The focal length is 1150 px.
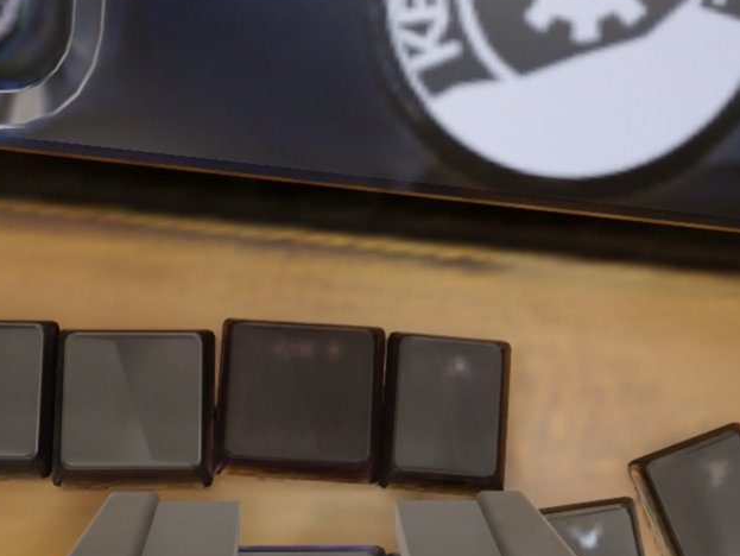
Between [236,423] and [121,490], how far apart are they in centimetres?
1.5

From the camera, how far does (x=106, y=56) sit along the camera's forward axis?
10.8 centimetres

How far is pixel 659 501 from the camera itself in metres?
0.128

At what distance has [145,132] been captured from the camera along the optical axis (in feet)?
0.361

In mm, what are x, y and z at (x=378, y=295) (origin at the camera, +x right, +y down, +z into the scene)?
(1, 2, 133)

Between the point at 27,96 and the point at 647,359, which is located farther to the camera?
the point at 647,359

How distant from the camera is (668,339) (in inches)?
5.30

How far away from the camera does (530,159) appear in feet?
0.370

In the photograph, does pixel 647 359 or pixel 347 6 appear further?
pixel 647 359

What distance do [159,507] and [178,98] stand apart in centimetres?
3.9

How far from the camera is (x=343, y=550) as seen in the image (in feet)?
0.406

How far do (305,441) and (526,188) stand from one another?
0.037 meters

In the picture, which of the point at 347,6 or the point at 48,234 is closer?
the point at 347,6

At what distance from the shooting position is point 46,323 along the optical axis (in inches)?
5.01

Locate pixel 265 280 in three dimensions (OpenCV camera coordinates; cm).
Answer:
(-1.2, 0.0, 13.2)

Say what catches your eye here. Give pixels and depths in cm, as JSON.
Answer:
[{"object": "blank keycap", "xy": [144, 385], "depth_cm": 12.6}, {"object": "dark keycap", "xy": [720, 548], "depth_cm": 12.7}]

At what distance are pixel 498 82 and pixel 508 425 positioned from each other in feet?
0.133

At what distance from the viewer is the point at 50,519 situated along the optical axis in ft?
0.409
